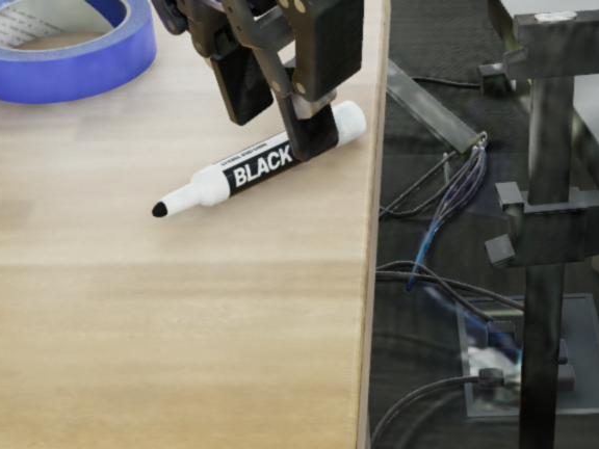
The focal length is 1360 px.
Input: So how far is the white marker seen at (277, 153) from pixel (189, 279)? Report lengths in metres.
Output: 0.085 m
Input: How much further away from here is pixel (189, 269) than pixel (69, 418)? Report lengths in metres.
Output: 0.076 m
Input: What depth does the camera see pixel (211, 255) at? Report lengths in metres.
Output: 0.572 m
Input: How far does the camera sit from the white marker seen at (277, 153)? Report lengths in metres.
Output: 0.612 m
